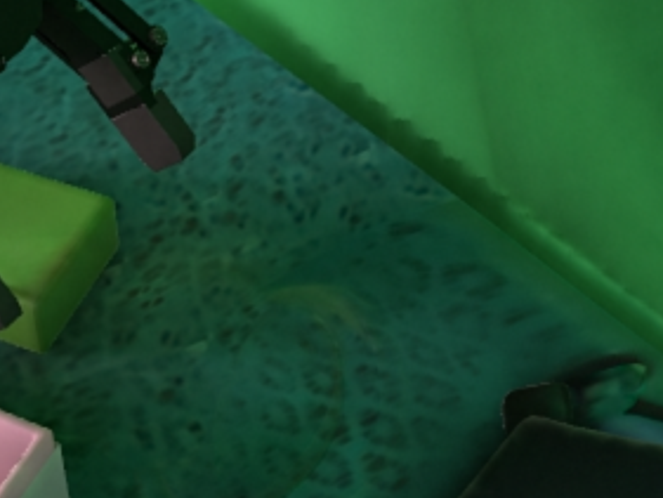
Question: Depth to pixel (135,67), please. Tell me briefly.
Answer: Measured from the camera, pixel (135,67) is 59.3 cm away.

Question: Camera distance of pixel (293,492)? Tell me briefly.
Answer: From the viewpoint of this photo, pixel (293,492) is 63.2 cm away.

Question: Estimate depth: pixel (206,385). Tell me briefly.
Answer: Pixel (206,385) sits 65.9 cm from the camera.

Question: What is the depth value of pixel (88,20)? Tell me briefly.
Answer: In camera coordinates, pixel (88,20) has a depth of 58.7 cm.

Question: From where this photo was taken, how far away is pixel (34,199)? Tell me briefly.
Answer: The z-distance from the camera to pixel (34,199) is 67.9 cm.

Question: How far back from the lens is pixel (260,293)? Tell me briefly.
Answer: Seen from the camera, pixel (260,293) lies at a depth of 68.4 cm.

